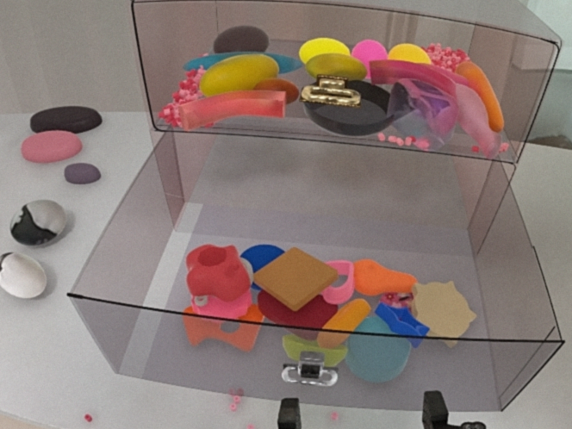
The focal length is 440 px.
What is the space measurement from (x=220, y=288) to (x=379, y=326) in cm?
13.2

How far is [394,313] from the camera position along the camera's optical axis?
1.120 feet

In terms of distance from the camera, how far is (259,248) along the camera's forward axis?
418 mm

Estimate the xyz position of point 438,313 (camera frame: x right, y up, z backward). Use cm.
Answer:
(13.1, -8.6, -35.6)

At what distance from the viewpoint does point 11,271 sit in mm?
370

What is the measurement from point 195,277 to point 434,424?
23.9 cm

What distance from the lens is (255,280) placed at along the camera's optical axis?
1.252 ft

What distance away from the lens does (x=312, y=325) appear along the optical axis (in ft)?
1.147

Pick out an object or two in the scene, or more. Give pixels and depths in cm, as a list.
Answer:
- blue cutter (394, 313): 34.1 cm
- pink toy (36, 147): 55.9 cm

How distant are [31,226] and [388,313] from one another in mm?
373

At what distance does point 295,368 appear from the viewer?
279 millimetres

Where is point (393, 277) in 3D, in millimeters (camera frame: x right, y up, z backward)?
(98, -58, -390)

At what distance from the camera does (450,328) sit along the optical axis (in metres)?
0.348

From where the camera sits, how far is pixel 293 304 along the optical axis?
348mm

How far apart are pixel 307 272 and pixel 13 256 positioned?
0.294 metres

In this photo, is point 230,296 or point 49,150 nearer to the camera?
point 230,296

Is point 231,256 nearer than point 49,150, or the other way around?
point 231,256
